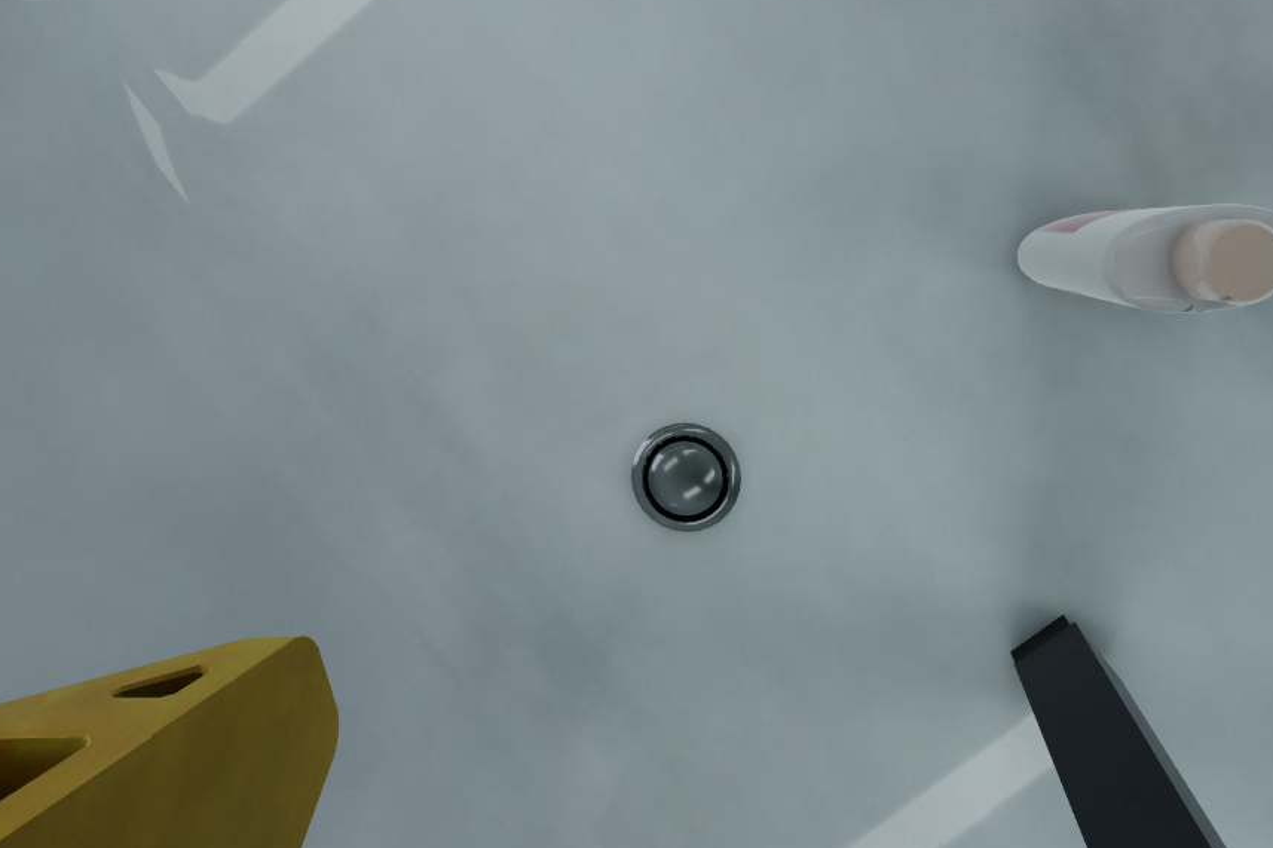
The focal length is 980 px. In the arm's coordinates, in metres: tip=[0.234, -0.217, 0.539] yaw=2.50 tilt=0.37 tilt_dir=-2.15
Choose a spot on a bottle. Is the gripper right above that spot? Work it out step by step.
Bottle: pixel (1138, 256)
Where the gripper would land: (835, 312)
Error right in the picture ≈ 0.115 m
Error up in the picture ≈ 0.032 m
Picture right, in the arm's axes = (cos(yaw), sin(yaw)) = (cos(2.50), sin(2.50)) = (-0.801, 0.598)
Picture up, in the arm's axes = (-sin(yaw), cos(yaw)) = (-0.598, -0.801)
Move = error right * picture right + error up * picture up = 0.115 * (-0.801, 0.598) + 0.032 * (-0.598, -0.801) = (-0.111, 0.043) m
Goal = tip + move = (0.234, -0.217) + (-0.111, 0.043) = (0.123, -0.174) m
Distance to move = sqrt((-0.111)^2 + 0.043^2) = 0.119 m
Lined up (within 0.02 m)? 0.119 >= 0.02, so no
